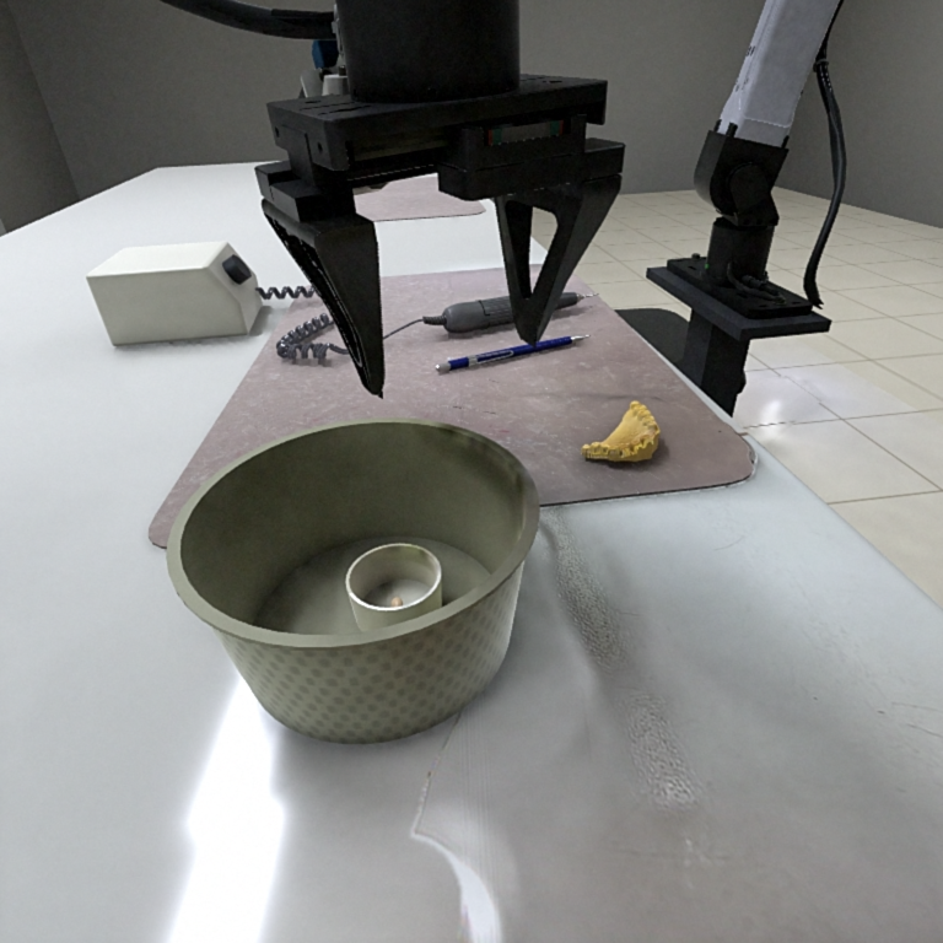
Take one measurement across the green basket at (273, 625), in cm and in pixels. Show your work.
Physical size ≈ 14.4 cm
Edges: (237, 668), (515, 457)
Size in pixels = √((515 - 237)² + (668 - 457)²) = 349 px
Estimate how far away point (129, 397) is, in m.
0.52
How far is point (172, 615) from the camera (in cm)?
30.0
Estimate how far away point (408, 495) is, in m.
0.33
